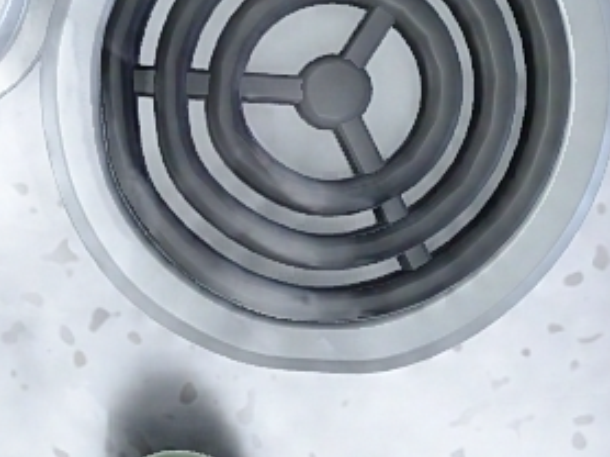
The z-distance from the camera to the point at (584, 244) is 213 mm.
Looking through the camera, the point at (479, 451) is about 215 mm away.
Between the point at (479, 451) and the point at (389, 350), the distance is 35 mm.
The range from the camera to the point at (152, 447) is 206 mm.
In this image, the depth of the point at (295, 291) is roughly 192 mm.
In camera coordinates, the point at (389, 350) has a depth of 201 mm.
